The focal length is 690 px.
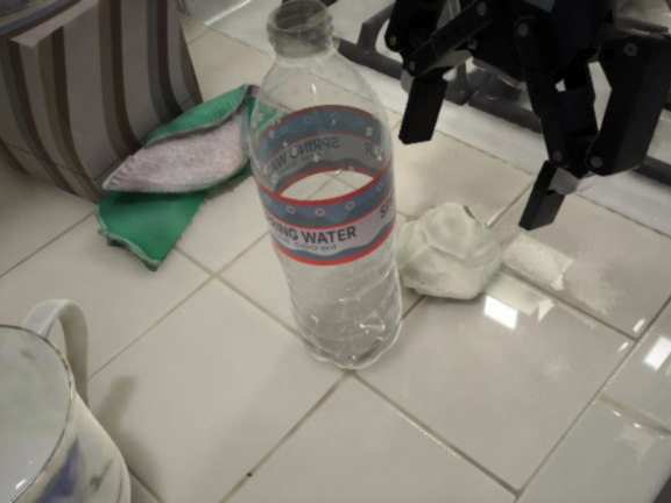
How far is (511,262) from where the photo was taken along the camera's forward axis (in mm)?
413

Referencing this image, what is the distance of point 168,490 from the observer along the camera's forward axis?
340 millimetres

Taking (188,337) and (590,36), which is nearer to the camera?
(590,36)

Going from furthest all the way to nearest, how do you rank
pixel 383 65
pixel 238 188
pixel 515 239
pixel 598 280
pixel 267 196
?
1. pixel 383 65
2. pixel 238 188
3. pixel 515 239
4. pixel 598 280
5. pixel 267 196

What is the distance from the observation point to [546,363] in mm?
366

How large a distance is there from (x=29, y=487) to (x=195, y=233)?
0.236 metres

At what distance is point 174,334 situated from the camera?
402 millimetres

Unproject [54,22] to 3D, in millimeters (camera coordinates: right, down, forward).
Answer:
(-160, -130, 397)

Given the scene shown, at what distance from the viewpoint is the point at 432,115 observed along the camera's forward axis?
1.268ft

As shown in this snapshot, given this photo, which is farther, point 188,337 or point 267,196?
point 188,337

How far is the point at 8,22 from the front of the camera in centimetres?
40.2

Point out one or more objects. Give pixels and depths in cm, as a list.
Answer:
- crumpled white paper (449,232): 39.3 cm
- green cloth (152,225): 45.2 cm
- clear plastic water bottle (346,171): 26.5 cm

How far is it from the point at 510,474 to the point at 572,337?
89mm

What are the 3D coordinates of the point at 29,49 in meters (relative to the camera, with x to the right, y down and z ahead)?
(-0.168, -0.111, 0.384)

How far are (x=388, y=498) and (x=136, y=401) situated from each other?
146 mm

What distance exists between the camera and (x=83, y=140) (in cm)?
43.6

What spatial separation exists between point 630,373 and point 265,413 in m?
0.193

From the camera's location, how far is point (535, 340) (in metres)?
0.376
